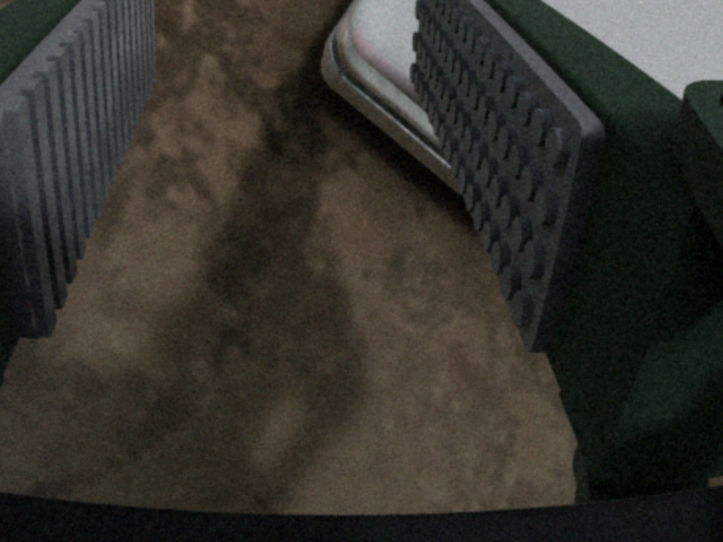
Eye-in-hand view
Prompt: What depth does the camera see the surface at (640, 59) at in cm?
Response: Roughly 19.1 cm.

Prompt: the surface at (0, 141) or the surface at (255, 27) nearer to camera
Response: Closer: the surface at (0, 141)

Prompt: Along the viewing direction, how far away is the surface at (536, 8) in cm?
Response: Maybe 8.1 cm.

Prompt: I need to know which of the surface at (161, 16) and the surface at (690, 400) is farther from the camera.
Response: The surface at (161, 16) is farther.

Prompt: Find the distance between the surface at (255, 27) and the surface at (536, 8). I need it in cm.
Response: My estimate is 10.1 cm.

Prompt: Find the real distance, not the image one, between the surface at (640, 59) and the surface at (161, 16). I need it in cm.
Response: It's about 12.4 cm.

